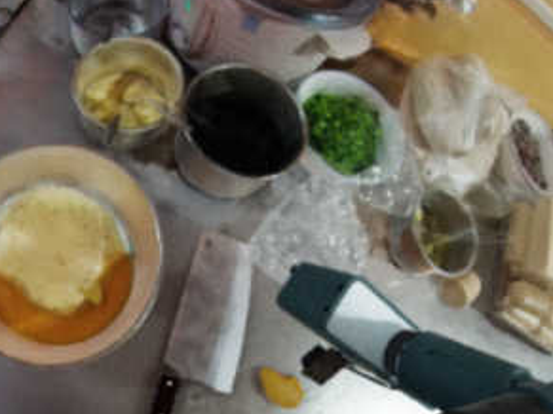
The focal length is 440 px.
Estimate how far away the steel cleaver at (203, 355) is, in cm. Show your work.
Actual size ≈ 8.6 cm
Edge pixels: (169, 345), (237, 366)
Apparent size = √((237 − 169)² + (366 − 345)²) = 71 px
Distance from the camera = focal length × actual size / apparent size = 440 × 8.6 / 71 = 53.3 cm
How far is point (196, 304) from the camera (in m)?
0.52
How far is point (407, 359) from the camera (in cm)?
27.6
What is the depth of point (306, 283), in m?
0.32
